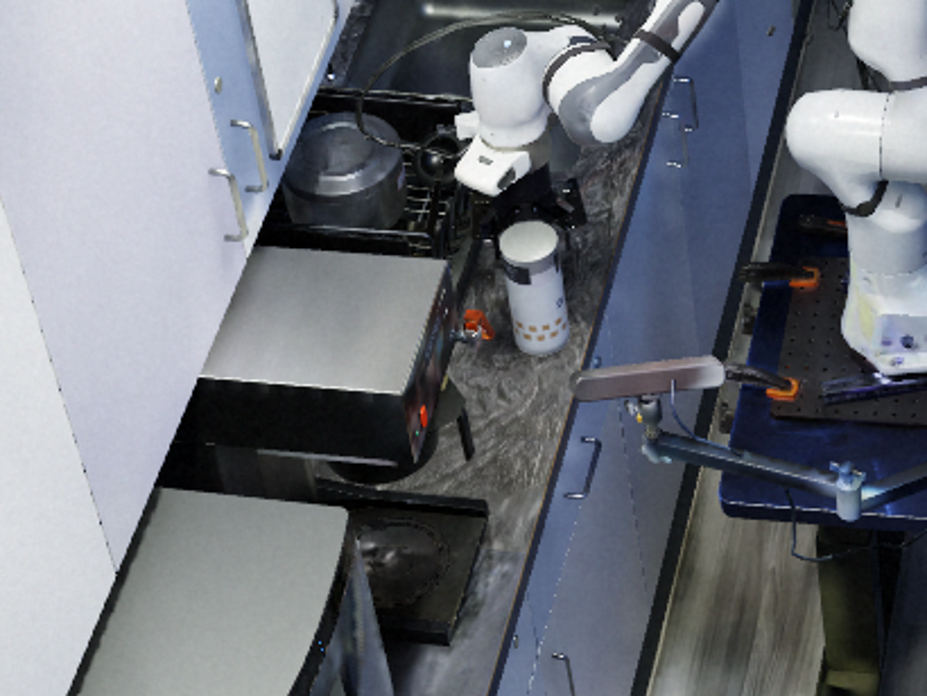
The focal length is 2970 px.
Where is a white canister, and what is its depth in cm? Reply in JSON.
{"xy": [539, 265], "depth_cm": 383.8}
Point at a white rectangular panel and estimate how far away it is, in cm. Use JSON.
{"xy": [261, 3], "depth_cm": 342.6}
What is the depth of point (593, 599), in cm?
414.4
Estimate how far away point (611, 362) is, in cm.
415.6
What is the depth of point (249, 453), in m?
3.475
